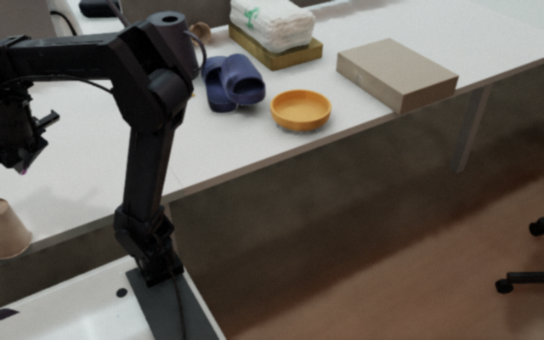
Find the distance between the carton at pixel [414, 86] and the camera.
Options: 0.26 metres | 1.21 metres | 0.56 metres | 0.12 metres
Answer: 1.21 metres
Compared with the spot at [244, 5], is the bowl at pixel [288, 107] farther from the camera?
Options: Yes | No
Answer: No
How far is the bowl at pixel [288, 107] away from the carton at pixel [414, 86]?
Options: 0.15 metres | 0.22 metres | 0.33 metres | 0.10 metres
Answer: 0.33 metres
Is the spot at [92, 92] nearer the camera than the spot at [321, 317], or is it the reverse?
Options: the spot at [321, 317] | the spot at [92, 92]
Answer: the spot at [92, 92]
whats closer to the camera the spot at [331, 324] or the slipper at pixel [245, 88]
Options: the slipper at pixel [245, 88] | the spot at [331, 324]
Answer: the slipper at pixel [245, 88]
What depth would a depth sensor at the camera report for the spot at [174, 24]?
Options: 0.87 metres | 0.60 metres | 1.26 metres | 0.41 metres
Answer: 1.26 metres
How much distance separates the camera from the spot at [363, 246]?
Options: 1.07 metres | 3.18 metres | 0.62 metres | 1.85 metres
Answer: 1.85 metres
